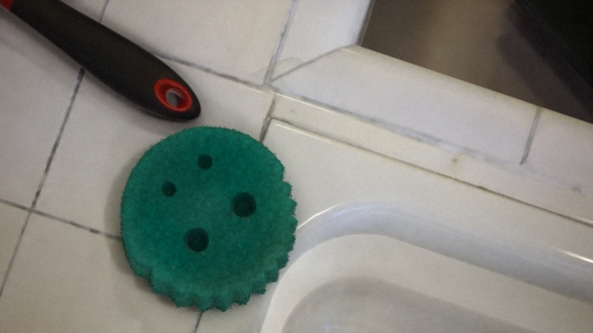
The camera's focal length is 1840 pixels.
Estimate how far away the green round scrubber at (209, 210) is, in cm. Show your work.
Physical span ≈ 10.2 cm
Edge pixels: (194, 306), (223, 127)
Span in the image = √((223 - 194)² + (306 - 127)²) = 181 px
Distance from the camera = focal length × physical span / span in the image = 1840 × 10.2 / 181 = 103.7 cm
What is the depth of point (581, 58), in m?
1.99
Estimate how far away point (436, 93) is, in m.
1.08
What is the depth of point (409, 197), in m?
1.06
